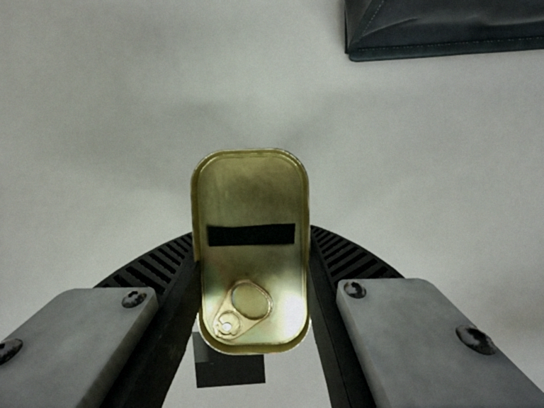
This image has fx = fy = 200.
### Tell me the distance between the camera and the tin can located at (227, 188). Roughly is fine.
4 inches

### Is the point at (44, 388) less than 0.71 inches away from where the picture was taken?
No

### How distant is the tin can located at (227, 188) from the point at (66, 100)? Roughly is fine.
8 inches

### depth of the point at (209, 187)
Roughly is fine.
4 inches

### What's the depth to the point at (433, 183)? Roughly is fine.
7 inches

